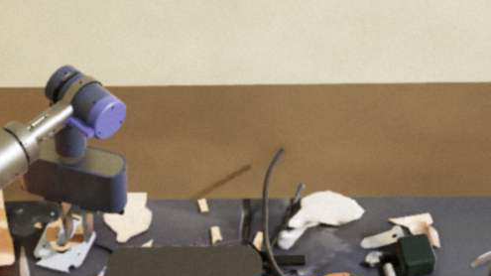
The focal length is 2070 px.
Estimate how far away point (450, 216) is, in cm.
311.4
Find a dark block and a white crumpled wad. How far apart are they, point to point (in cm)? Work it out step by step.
Dark block: pixel (422, 257), depth ≈ 302.1 cm
White crumpled wad: pixel (338, 208), depth ≈ 310.9 cm
Offset in the image plane ≈ 13.4 cm
Depth offset = 310.9 - 302.1 = 8.8 cm
Distance = √(offset in the image plane² + depth offset²) = √(13.4² + 8.8²) = 16.0 cm
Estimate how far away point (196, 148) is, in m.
3.192
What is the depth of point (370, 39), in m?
3.012
